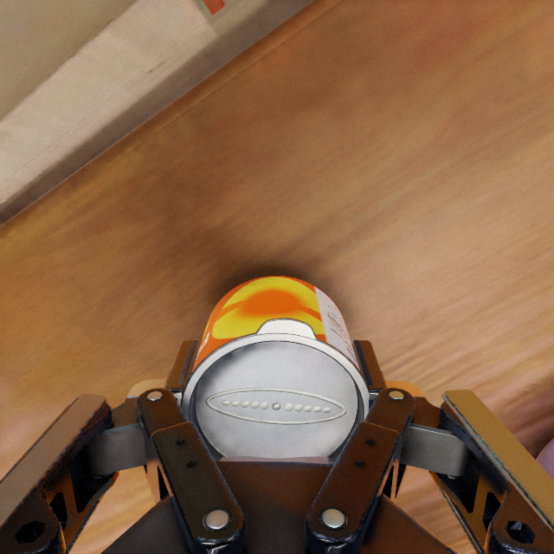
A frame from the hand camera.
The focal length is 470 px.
**Question:** Distance between the point at (375, 82) and the point at (511, 66) please
Use centimeters.
**Answer:** 5.4 cm

**Question:** Any idea how far the point at (104, 122) is from the point at (81, 11) (centimeters)?
**Answer:** 8.5 cm

**Question:** Kindly provide the distance between the point at (61, 52) and the point at (353, 450). Use centimeters.
**Answer:** 15.6 cm

**Question:** Seen from the camera, which is farther off, the point at (375, 82) or the point at (61, 52)?
**Answer:** the point at (375, 82)

**Question:** What depth would a depth sensor at the camera report for the point at (353, 450) (centimeters)?
**Answer:** 11.7 cm

**Question:** Is the point at (81, 11) nearer to the camera than the point at (104, 122), or the other way round?
**Answer:** the point at (81, 11)

**Question:** Check whether the distance from the camera to the point at (511, 66) is below 8 cm. Return a boolean.
**Answer:** false

**Question:** So how far away from us is the point at (125, 223) in this picture (centimeters)?
**Answer:** 20.9 cm

